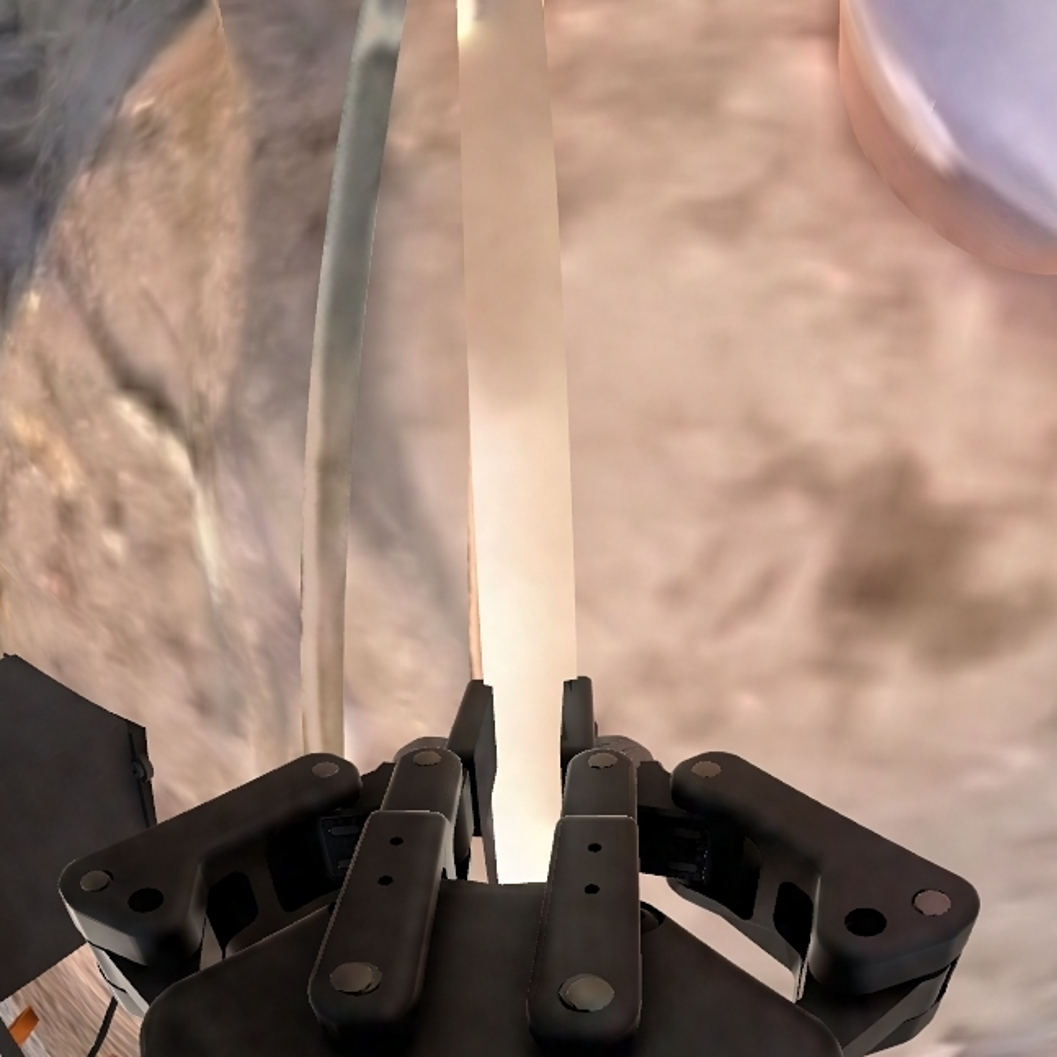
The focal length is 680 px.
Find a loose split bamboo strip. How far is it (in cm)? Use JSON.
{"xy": [503, 201], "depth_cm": 14.9}
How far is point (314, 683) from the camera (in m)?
0.243
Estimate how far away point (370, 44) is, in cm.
20.8
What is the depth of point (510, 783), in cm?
15.3
